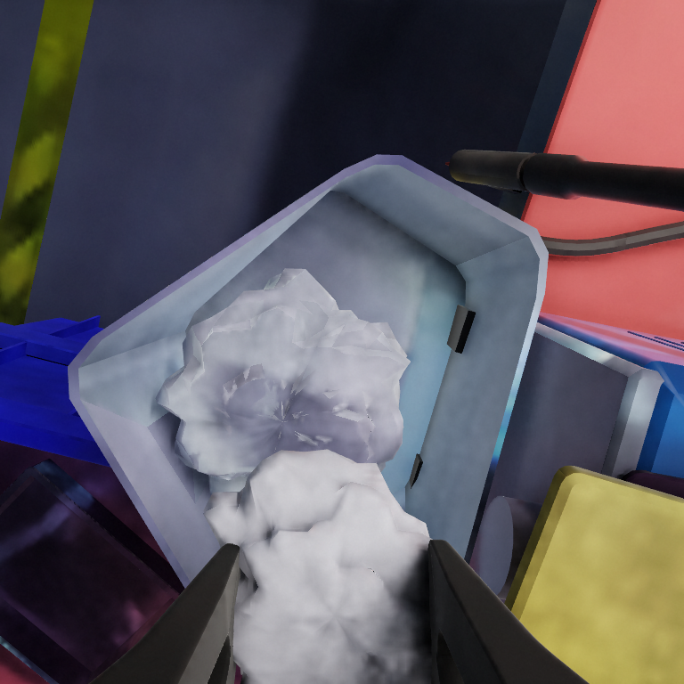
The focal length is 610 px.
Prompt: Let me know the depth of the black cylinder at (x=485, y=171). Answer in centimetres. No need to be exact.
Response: Around 21 cm.

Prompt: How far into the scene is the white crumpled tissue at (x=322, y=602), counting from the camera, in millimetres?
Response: Around 100 mm.

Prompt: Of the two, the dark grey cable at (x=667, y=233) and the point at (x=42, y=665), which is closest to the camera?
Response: The dark grey cable at (x=667, y=233).

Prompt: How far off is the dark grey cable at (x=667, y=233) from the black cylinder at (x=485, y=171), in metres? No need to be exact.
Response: Around 0.07 m.

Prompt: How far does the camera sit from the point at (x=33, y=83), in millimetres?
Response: Around 894 mm.

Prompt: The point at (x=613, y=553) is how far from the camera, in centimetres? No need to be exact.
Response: Around 12 cm.

